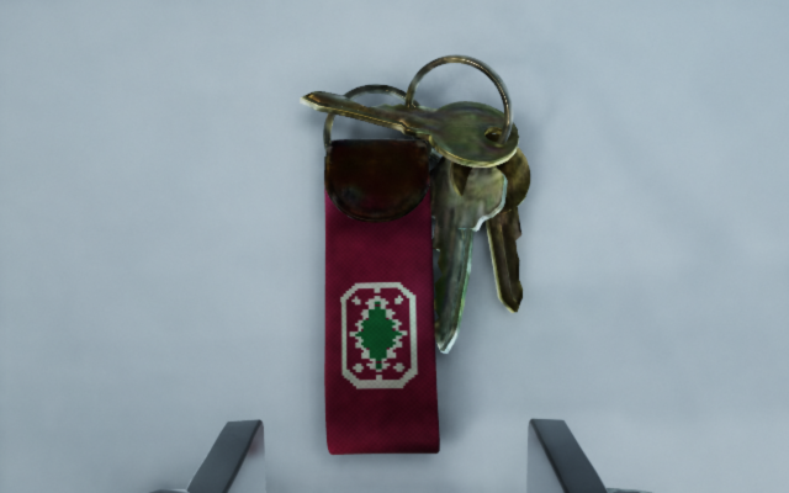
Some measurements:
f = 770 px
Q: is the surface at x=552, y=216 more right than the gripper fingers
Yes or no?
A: yes
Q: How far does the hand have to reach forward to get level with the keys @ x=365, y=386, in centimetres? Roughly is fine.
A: 4
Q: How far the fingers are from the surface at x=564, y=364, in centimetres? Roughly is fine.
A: 7
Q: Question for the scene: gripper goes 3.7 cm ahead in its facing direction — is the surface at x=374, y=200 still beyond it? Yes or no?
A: yes
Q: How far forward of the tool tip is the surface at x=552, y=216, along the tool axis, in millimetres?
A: 64
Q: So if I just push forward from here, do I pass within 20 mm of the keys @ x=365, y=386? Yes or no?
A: yes
